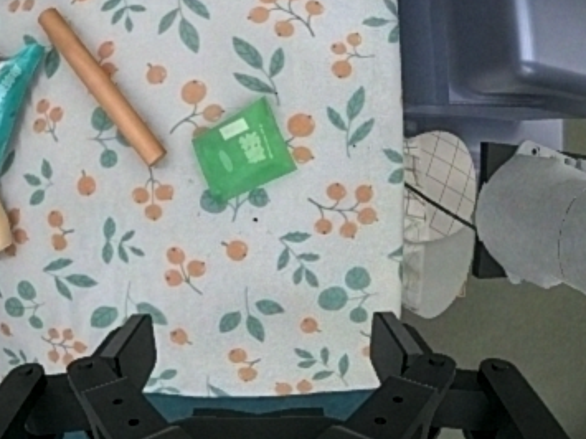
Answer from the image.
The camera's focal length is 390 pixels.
Judging by the image, how wide do you think the green packet is, in cm?
9.3
Along the viewing direction, how far away is the wooden rod, in cm?
36.8
